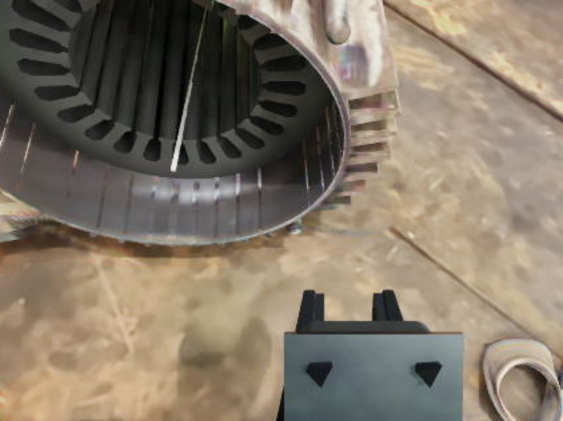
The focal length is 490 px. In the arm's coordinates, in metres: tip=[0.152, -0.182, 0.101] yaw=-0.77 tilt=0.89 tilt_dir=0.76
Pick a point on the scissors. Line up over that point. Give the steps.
Scissors: at (506, 357)
Where the gripper would land: (333, 359)
Error right in the picture ≈ 0.083 m
Error up in the picture ≈ 0.000 m
Picture right, in the arm's axes = (cos(yaw), sin(yaw)) = (cos(-0.77), sin(-0.77)) = (0.718, -0.696)
Picture up, in the arm's axes = (-sin(yaw), cos(yaw)) = (0.696, 0.718)
Move = error right × picture right + error up × picture up = 0.083 × (0.718, -0.696) + 0.000 × (0.696, 0.718) = (0.060, -0.058) m
Goal = tip + move = (0.152, -0.182) + (0.060, -0.058) = (0.212, -0.240) m
Distance to move = √(0.060² + (-0.058)²) = 0.083 m
Lined up before the move (within 0.02 m)? 0.083 ≥ 0.02, so no
